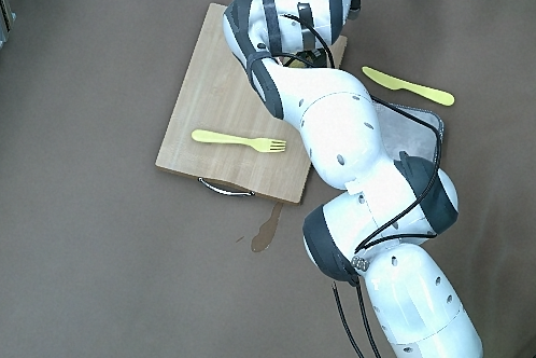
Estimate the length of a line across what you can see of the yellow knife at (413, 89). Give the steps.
Physical size: about 16.5 cm
Edge pixels: (365, 73), (453, 102)
Apparent size = sqrt((453 - 365)^2 + (102 - 73)^2) = 93 px
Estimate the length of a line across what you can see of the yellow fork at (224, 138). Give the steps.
Physical size: about 16.1 cm
Edge pixels: (191, 134), (284, 148)
Apparent size = sqrt((284 - 191)^2 + (148 - 134)^2) = 94 px
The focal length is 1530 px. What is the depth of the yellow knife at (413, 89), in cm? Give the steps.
Distance from the camera = focal length * physical size / apparent size = 1530 * 16.5 / 93 = 271.5 cm
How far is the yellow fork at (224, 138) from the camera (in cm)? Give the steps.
Distance from the camera = focal length * physical size / apparent size = 1530 * 16.1 / 94 = 262.1 cm
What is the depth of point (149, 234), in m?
2.584
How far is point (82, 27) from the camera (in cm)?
275.3
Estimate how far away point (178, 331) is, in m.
2.512
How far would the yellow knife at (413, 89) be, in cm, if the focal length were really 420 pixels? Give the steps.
Distance from the camera = focal length * physical size / apparent size = 420 * 16.5 / 93 = 74.5 cm
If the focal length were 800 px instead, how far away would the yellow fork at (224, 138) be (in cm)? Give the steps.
Distance from the camera = focal length * physical size / apparent size = 800 * 16.1 / 94 = 137.0 cm
